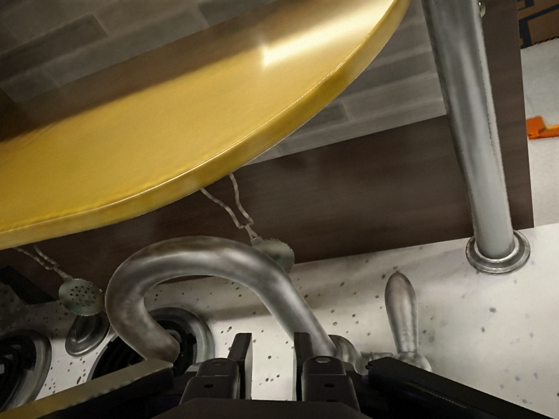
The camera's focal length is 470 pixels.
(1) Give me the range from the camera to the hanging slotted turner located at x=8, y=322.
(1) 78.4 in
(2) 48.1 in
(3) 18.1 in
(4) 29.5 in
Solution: 3
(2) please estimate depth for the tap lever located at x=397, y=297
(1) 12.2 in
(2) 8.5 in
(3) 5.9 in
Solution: 1
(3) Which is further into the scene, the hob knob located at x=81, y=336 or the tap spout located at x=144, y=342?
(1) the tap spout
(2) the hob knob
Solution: 2
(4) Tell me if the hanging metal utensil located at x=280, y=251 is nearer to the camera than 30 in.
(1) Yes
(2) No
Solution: 1
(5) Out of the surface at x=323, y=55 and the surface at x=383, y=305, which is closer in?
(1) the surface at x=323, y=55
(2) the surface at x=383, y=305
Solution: 1
